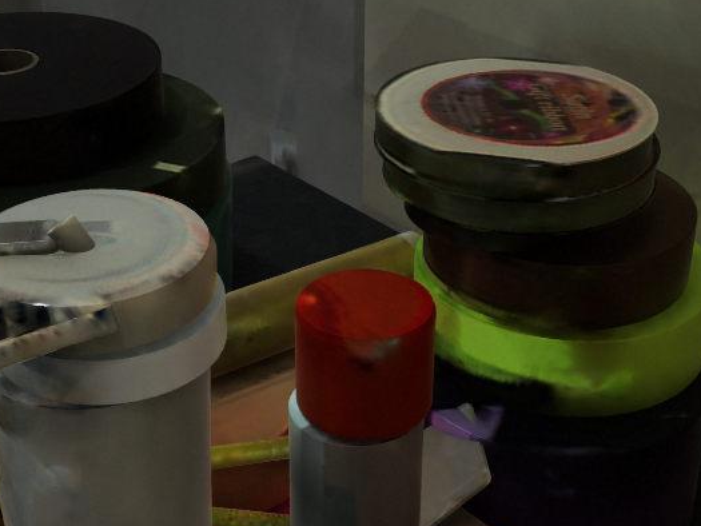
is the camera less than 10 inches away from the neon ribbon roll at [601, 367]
no
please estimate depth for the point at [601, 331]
Depth: 24.4 inches.
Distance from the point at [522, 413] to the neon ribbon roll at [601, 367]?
Estimated: 1.8 inches.
